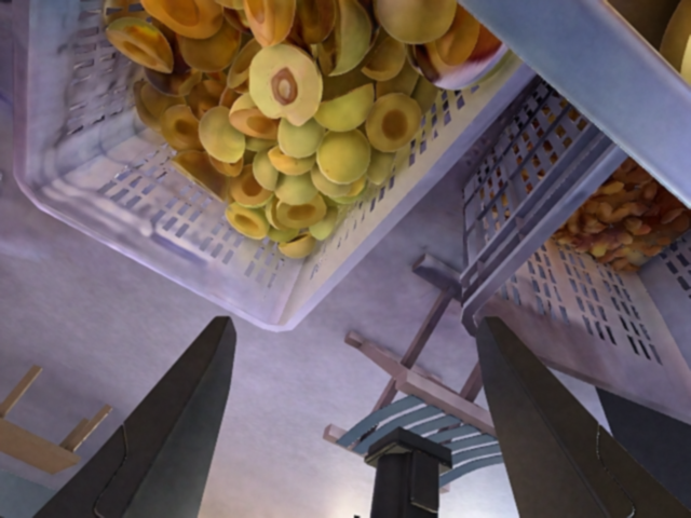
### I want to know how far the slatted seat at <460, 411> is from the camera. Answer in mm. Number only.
538

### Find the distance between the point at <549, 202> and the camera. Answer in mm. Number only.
316

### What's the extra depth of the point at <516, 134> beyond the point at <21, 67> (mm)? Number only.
147

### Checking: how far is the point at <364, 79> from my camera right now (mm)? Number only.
373

